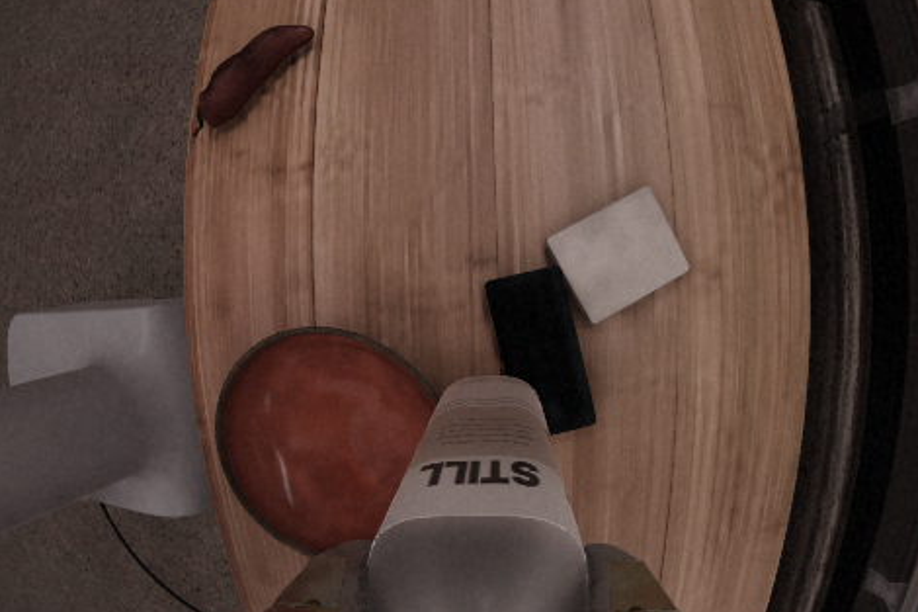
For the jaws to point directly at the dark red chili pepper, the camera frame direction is up.
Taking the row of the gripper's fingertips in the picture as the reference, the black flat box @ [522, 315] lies above it.
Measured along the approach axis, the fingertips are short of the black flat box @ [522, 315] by 24 centimeters.
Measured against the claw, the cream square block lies right.
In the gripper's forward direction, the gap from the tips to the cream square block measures 24 centimeters.
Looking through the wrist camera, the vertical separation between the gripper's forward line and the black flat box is 5 centimeters up.
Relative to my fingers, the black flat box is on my right.
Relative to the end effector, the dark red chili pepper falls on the left.
